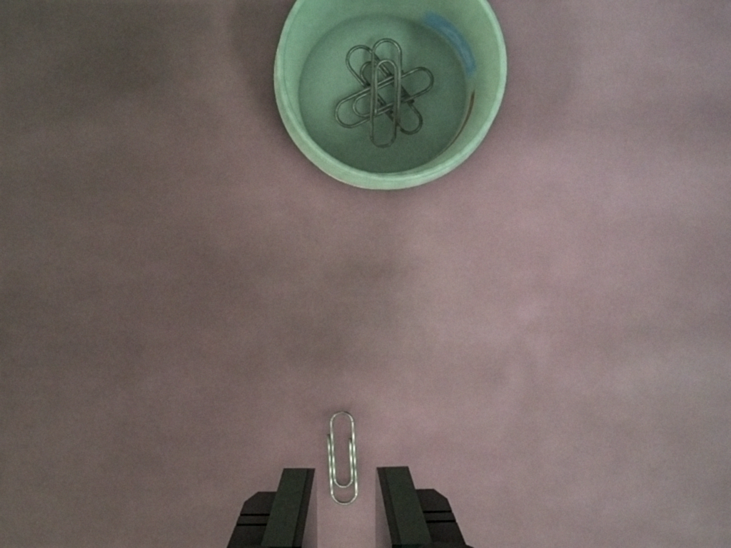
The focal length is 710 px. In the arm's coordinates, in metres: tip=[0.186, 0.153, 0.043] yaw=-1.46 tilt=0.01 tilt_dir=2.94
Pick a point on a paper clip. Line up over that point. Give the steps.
Paper clip: pixel (352, 464)
Going straight down, the gripper lands at: (346, 435)
Gap right in the image ≈ 0.001 m
Gap up in the image ≈ -0.007 m
Image right, in the arm's axes = (cos(yaw), sin(yaw)) = (cos(-1.46), sin(-1.46)) = (0.111, -0.994)
Image up, in the arm's axes = (-sin(yaw), cos(yaw)) = (0.994, 0.111)
Move = gap right × image right + gap up × image up = 0.001 × (0.111, -0.994) + (-0.007) × (0.994, 0.111) = (-0.007, -0.002) m
Target = tip + move = (0.186, 0.153) + (-0.007, -0.002) = (0.179, 0.151) m
Length of the move = √((-0.007)² + (-0.002)²) = 0.007 m
Lined up to begin with (within 0.02 m)? 0.007 < 0.02, so yes
